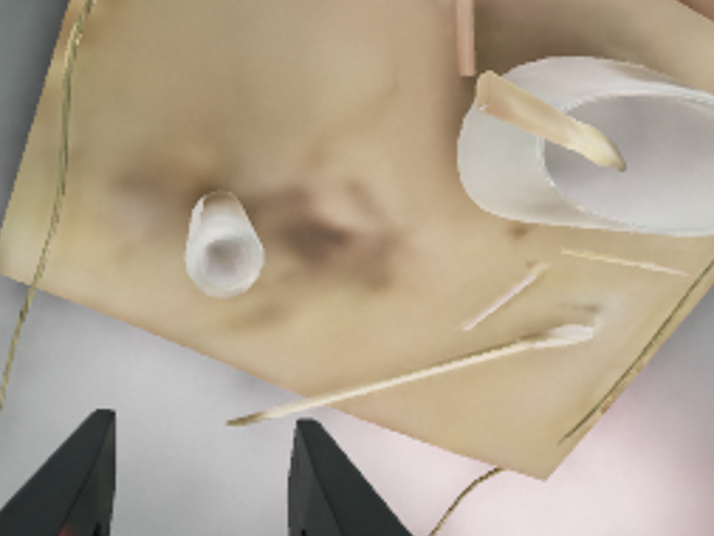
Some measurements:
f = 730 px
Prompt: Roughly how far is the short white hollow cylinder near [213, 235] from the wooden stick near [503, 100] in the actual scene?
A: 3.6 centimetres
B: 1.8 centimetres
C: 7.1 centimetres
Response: C

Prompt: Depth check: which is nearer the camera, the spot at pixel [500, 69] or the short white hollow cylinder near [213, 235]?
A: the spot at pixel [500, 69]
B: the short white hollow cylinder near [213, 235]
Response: B

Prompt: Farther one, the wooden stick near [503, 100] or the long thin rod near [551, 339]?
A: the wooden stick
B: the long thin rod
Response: B

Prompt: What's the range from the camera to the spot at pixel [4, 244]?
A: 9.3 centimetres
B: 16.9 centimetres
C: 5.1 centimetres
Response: B

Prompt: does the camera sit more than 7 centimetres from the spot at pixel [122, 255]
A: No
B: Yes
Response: B

